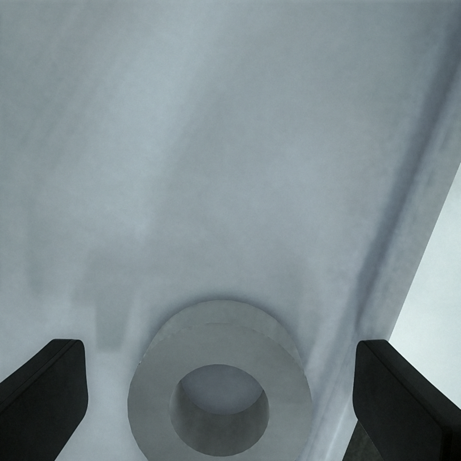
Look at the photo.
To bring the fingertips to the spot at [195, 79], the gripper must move 0.007m left, 0.079m up and 0.007m forward.
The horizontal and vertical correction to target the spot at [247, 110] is 0.008m right and 0.071m up.
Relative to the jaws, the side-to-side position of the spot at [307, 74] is 0.024m right.
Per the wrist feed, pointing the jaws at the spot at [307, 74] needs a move up.
